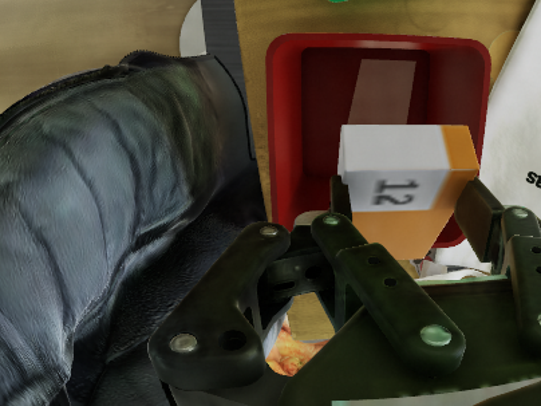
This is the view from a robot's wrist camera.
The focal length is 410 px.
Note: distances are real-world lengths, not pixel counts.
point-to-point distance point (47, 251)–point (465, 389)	217 mm
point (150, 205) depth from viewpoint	342 mm
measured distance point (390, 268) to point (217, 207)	427 mm
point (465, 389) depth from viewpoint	63 mm
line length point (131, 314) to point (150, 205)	93 mm
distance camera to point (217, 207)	505 mm
